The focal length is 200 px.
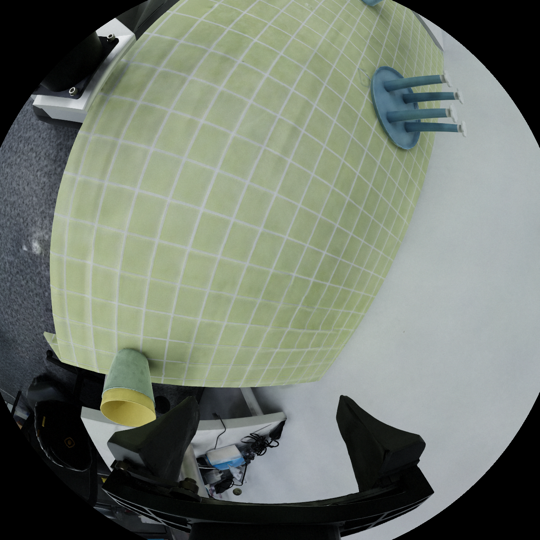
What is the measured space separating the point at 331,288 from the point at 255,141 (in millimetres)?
274

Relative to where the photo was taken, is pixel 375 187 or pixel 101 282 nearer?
pixel 101 282

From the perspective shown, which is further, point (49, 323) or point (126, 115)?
point (49, 323)

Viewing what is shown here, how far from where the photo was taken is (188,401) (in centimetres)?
10.7

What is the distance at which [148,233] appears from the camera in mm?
201

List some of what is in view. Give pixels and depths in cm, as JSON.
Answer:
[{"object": "blue cup stand", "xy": [400, 127], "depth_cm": 28.0}, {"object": "yellow cup", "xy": [118, 412], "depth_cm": 17.7}, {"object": "green cup", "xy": [129, 361], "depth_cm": 21.3}]

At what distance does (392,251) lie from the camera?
40.7 cm

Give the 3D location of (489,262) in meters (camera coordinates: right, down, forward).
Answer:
(0.420, -0.015, 0.228)

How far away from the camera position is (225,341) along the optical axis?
1.014 feet

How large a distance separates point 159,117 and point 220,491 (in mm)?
1385

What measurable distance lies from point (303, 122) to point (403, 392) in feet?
1.72

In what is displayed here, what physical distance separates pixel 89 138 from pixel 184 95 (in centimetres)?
11.6

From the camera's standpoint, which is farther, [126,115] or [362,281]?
[362,281]

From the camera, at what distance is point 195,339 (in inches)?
11.16

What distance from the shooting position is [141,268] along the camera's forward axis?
0.21 metres

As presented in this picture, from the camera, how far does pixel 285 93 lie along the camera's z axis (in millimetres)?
191

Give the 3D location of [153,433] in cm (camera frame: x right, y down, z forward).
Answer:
(-5.7, 7.9, 6.5)

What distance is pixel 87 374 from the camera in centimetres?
79.5
